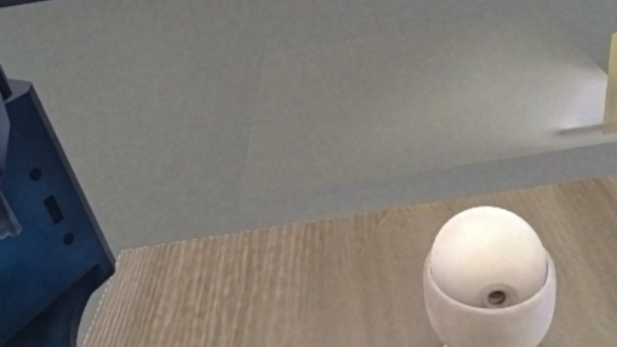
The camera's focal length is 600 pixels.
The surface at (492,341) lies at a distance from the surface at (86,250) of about 15.3 cm.
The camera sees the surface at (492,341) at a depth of 20.9 cm.
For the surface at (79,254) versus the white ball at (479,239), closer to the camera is the surface at (79,254).
